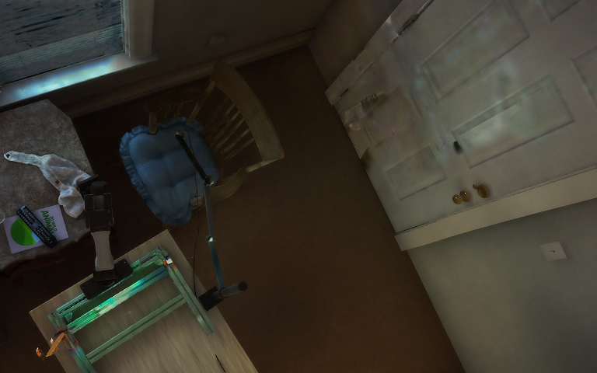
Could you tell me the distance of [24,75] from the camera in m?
2.39

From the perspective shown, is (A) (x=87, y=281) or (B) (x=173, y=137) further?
(B) (x=173, y=137)

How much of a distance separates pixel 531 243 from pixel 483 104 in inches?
25.73

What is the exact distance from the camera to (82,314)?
7.177 ft

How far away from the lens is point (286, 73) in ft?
11.51

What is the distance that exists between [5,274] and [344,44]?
6.977 ft

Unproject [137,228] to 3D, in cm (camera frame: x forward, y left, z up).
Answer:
(303.1, 88.2, -22.8)

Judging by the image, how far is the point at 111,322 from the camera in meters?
2.21

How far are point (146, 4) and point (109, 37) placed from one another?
10.83 inches

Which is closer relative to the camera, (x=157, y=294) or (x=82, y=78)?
(x=157, y=294)

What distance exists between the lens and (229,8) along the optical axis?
2674 mm

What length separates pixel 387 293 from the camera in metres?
3.36

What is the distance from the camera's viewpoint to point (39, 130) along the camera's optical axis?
2.45 meters

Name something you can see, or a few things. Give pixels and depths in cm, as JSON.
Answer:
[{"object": "white tea towel", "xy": [68, 176], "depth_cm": 241.8}, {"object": "magazine book", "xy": [16, 238], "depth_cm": 232.0}, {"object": "rocking chair", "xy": [239, 90], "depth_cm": 244.1}, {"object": "black remote control", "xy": [29, 216], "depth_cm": 233.2}]

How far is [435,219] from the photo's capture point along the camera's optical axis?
301.1 cm

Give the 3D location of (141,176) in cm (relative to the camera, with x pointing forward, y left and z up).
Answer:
(263.2, 75.1, 5.0)

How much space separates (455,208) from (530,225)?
46.7cm

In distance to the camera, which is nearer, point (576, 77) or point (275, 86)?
point (576, 77)
